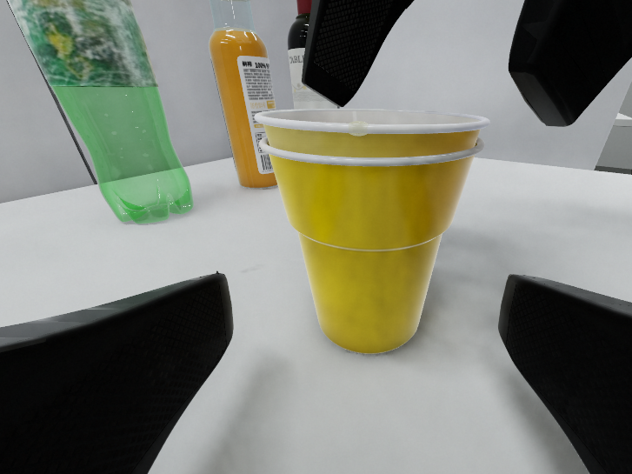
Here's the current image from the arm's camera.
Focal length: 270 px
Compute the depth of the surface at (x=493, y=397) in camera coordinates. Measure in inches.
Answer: 3.3
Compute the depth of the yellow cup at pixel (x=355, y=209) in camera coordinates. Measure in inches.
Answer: 2.8
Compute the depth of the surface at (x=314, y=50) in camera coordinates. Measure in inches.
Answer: 4.6
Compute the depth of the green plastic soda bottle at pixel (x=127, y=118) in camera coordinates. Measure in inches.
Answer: 8.8
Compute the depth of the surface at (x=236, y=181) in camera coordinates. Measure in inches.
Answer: 14.2
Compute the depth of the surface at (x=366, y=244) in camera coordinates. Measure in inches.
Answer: 3.0
